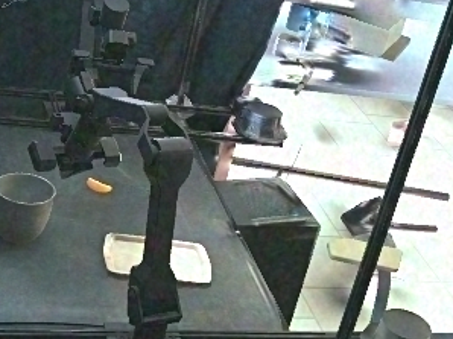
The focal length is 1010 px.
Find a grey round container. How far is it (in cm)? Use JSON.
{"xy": [25, 198], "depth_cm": 213.3}
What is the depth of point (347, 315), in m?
1.779
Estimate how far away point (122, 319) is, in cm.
193.2
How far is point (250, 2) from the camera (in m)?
2.915
